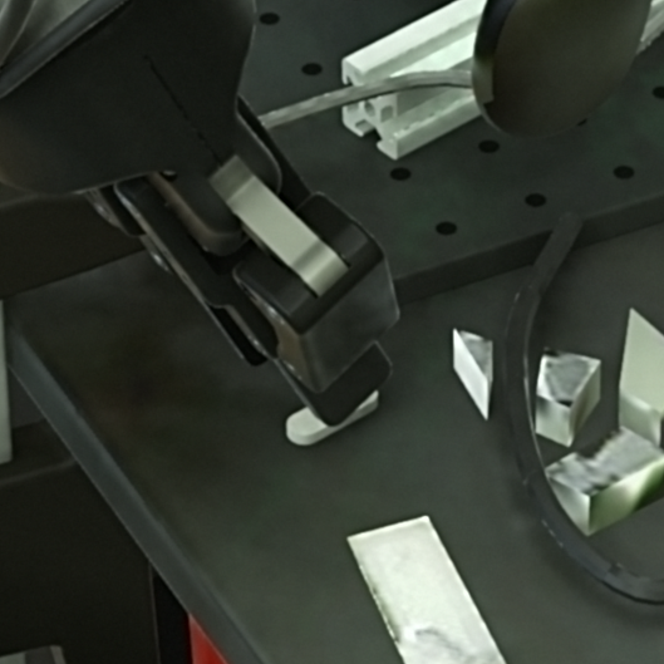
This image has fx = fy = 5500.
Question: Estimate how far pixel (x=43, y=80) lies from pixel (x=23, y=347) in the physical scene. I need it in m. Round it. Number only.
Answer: 0.2

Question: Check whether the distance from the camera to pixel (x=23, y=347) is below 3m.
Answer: Yes.

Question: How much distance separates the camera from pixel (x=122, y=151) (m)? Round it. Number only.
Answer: 1.2

